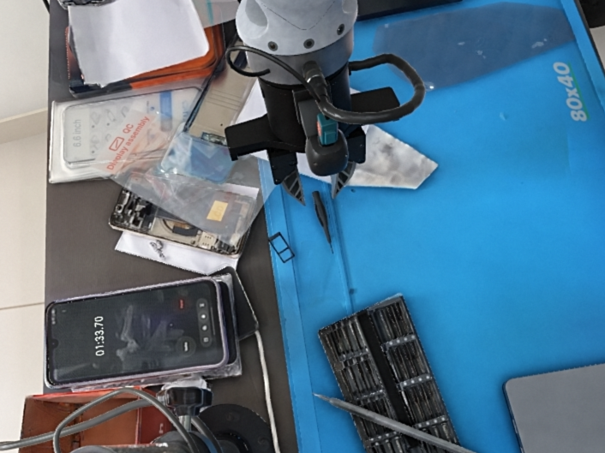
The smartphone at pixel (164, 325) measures 8cm across.
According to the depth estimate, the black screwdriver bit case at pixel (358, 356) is 47cm from the camera.
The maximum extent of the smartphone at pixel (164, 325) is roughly 17cm.
